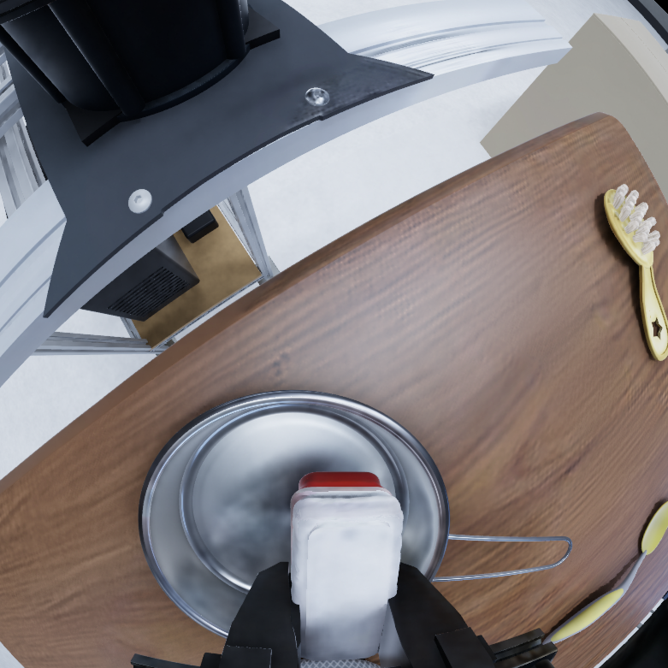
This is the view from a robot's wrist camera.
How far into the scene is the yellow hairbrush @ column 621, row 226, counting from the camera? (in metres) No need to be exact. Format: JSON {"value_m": 0.14}
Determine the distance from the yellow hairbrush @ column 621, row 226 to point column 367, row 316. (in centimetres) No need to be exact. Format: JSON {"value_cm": 16}
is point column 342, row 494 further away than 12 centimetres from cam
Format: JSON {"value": false}
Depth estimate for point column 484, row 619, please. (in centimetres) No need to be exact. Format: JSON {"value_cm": 13}
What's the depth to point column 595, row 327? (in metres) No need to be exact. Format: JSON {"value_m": 0.14}
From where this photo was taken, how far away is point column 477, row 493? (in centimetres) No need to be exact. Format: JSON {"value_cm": 13}
